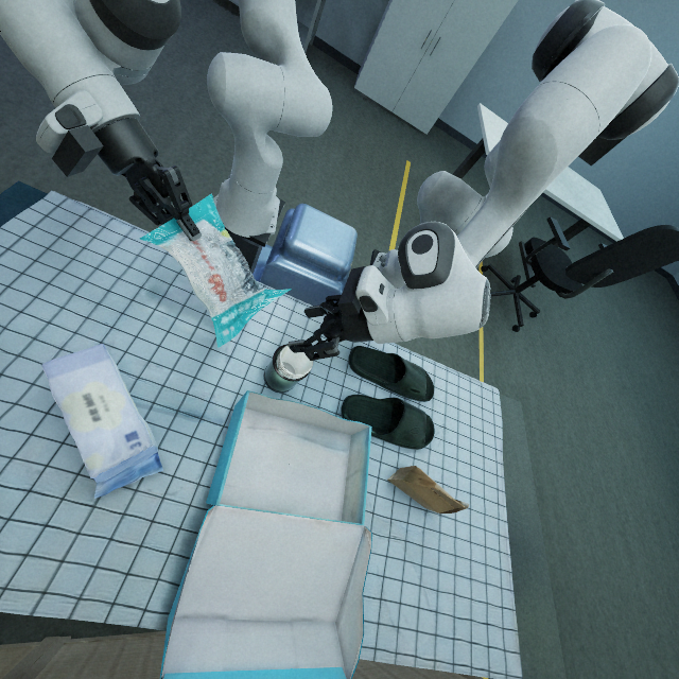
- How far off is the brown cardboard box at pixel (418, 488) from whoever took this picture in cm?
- 70.7 centimetres
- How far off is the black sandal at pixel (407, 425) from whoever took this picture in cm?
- 79.6 centimetres
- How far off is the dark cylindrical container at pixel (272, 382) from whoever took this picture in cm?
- 71.6 centimetres
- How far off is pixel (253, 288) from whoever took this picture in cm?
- 60.8 centimetres
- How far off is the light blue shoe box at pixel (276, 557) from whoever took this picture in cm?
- 55.5 centimetres
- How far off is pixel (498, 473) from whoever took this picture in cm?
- 92.6 centimetres
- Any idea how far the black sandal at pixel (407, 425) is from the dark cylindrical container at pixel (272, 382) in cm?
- 34.9 centimetres
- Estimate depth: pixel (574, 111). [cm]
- 41.1 centimetres
